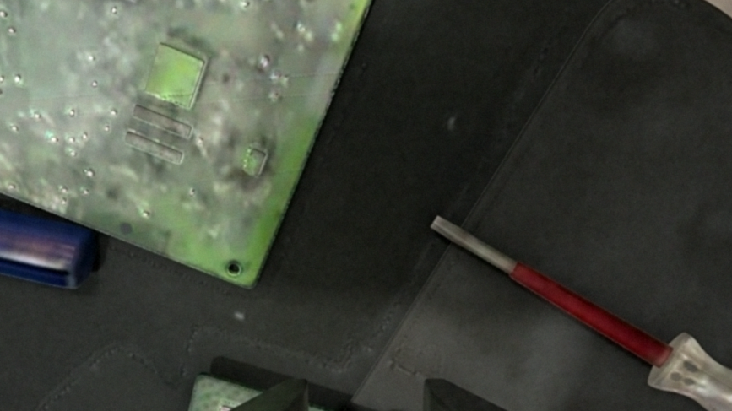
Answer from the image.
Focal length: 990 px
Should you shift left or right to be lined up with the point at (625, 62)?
right
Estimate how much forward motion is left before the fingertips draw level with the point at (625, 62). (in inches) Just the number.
2
